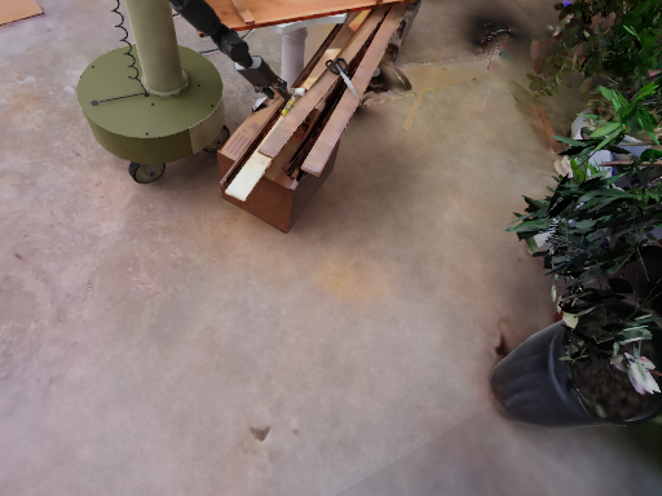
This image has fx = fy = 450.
- Which sits closer to the camera, the wood strip near (247, 154) or the white pedestal near (296, 36), in this frame?
- the wood strip
- Which sits closer to the camera, the lumber board near (310, 94) or the surface at (605, 45), in this frame?
- the lumber board near (310, 94)
- Which sits closer to the camera, the big black pot near (530, 385) or the surface at (595, 355), in this frame?
- the surface at (595, 355)
